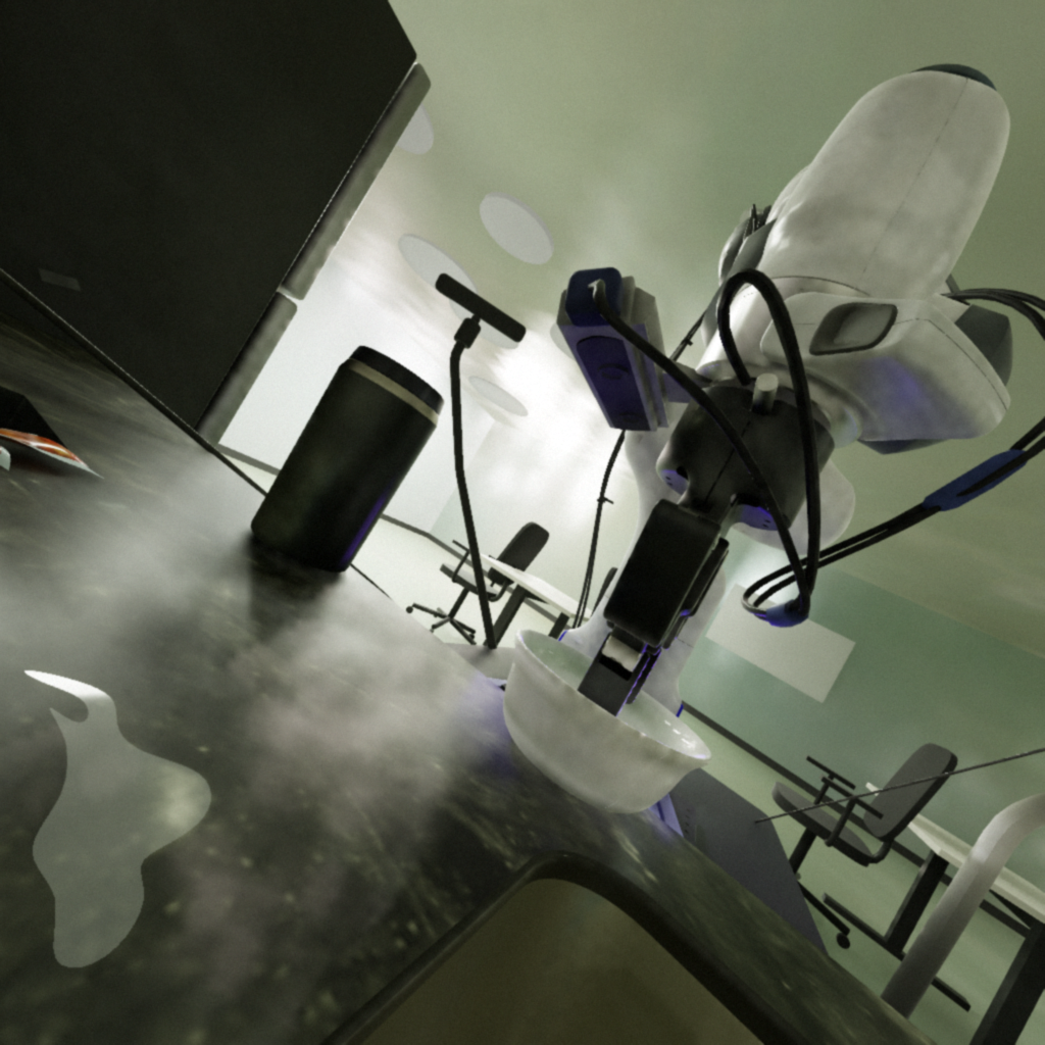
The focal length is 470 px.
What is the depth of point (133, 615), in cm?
17.3
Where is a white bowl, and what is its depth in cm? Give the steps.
Pixel: (551, 674)
Endpoints: (507, 679), (674, 786)
Span in the image = √((674 − 507)² + (786 − 679)²) = 198 px
Physical span ≈ 9.3 cm
Distance = focal length × physical span ÷ span in the image = 470 × 9.3 ÷ 198 = 22.1 cm
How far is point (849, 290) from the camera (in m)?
0.21
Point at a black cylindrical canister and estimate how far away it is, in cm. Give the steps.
Pixel: (374, 457)
Endpoints: (295, 560), (395, 382)
Span in the image = √((395 − 295)² + (560 − 382)²) = 204 px
Physical span ≈ 14.5 cm
Distance = focal length × physical span ÷ span in the image = 470 × 14.5 ÷ 204 = 33.4 cm
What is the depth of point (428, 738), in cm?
20.6
